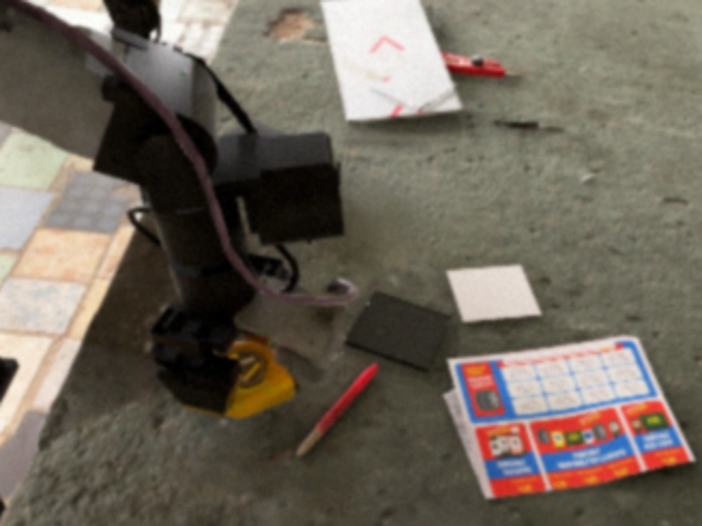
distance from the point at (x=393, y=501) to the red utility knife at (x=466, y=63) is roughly 0.77 meters
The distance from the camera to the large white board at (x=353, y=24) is 1.24 meters.
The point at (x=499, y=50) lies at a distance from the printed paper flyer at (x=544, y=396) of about 0.72 meters.
